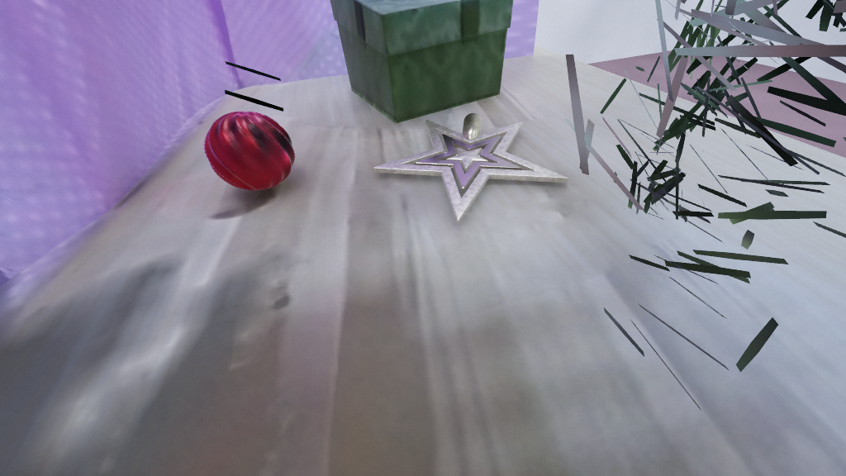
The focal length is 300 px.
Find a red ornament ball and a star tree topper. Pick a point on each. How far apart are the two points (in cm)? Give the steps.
Red ornament ball: pixel (245, 165), depth ≈ 21.5 cm
Star tree topper: pixel (492, 170), depth ≈ 23.9 cm
Gap in the image plane ≈ 18.0 cm
Depth gap = 23.9 - 21.5 = 2.4 cm
Straight-line distance = sqrt(gap in the image plane^2 + depth gap^2) = sqrt(18.0^2 + 2.4^2) = 18.2 cm
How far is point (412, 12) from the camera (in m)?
0.28
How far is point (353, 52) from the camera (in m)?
0.36
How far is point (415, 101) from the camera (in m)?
0.33
